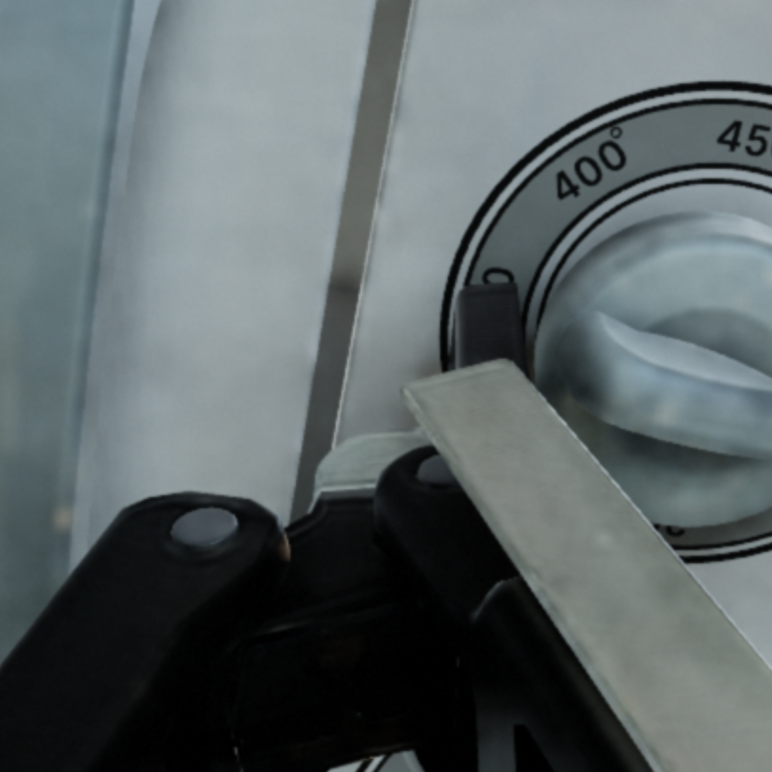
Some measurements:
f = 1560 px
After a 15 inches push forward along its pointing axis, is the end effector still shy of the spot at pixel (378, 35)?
no
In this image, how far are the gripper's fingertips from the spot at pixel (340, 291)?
12.8 inches
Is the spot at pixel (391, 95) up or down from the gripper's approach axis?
down
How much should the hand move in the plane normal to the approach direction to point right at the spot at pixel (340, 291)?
2.8 inches left and 4.6 inches down
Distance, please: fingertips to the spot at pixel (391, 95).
12.2 inches
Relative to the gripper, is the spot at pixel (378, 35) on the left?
yes
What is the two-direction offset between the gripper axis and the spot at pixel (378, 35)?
2.2 inches left and 1.5 inches down
